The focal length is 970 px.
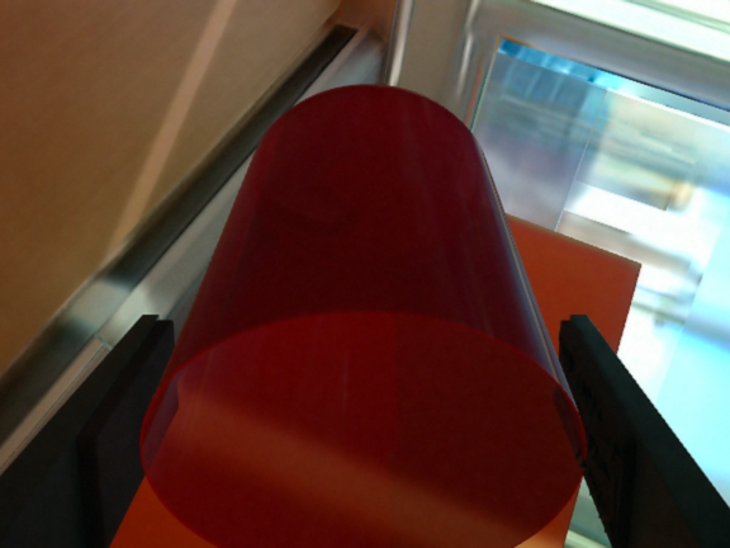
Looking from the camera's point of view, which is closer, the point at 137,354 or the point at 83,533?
the point at 83,533

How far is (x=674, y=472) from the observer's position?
0.13 meters

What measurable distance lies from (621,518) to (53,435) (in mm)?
85

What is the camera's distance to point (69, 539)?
0.14m

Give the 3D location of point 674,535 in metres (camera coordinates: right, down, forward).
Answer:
(0.039, 0.033, 0.123)

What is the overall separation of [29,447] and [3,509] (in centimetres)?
1.7

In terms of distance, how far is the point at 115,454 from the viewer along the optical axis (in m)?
0.15

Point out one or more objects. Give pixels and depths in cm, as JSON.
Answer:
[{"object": "dark red plastic cup", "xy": [352, 296], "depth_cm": 14.7}]

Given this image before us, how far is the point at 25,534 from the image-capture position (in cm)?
12.4

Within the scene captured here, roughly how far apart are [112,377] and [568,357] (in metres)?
0.08

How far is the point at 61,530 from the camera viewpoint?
0.451ft

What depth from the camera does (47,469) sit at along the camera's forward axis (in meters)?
0.13

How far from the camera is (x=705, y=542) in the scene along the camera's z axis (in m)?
0.11

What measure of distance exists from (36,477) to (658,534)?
0.275 ft

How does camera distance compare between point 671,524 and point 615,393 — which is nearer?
point 671,524

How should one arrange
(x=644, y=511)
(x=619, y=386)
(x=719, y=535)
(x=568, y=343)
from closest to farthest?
(x=719, y=535)
(x=644, y=511)
(x=619, y=386)
(x=568, y=343)

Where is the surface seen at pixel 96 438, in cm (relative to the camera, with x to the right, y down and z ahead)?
(-3.9, 2.4, 14.4)

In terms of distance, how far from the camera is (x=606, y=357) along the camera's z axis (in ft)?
0.56
